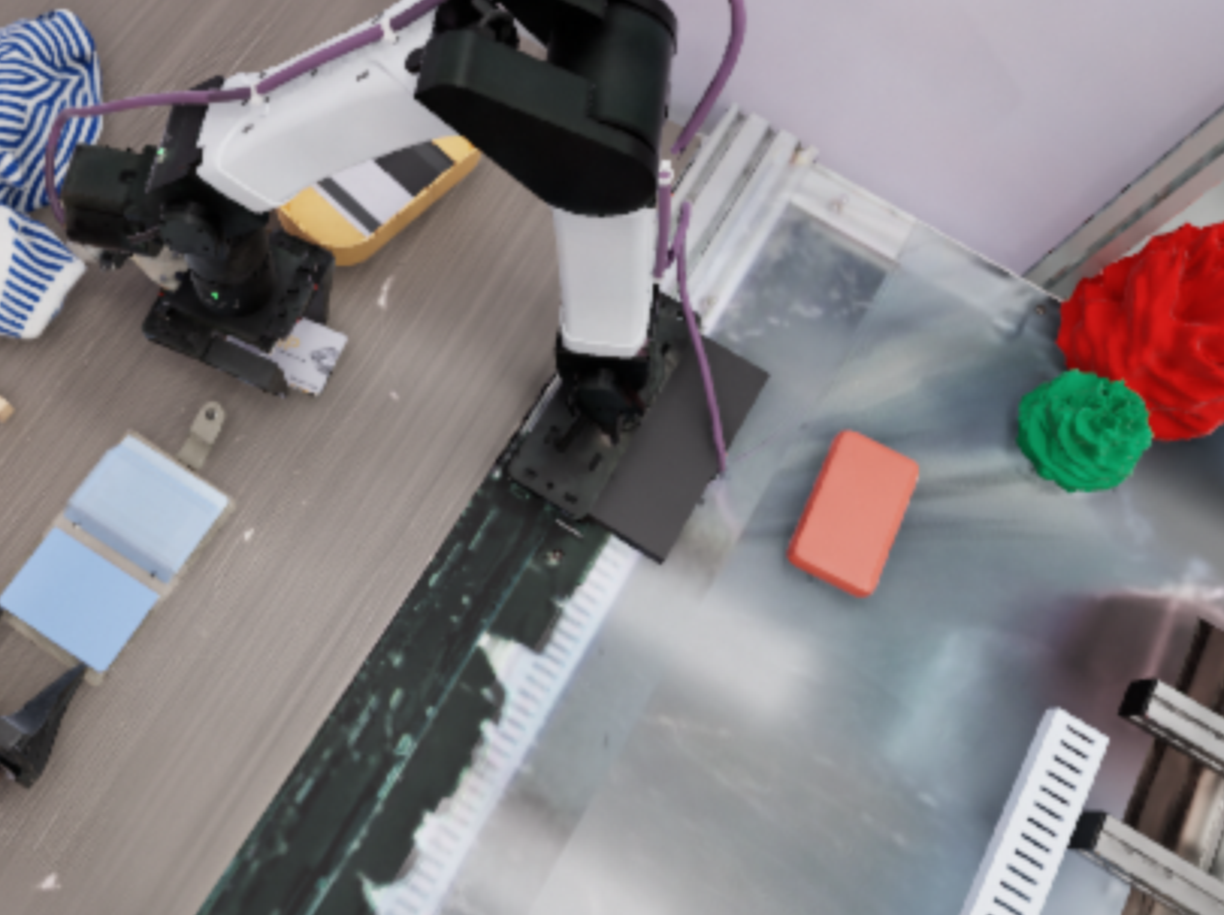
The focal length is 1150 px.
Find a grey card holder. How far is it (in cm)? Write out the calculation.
Pixel: (128, 560)
Edge pixels: (39, 647), (226, 414)
Size in pixels = sqrt((226 - 39)^2 + (647 - 414)^2) = 299 px
Physical size ≈ 21.5 cm
Depth = focal length * physical size / size in pixels = 1150 * 21.5 / 299 = 82.7 cm
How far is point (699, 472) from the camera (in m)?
0.890
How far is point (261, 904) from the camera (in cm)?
78.3
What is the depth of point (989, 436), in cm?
93.9
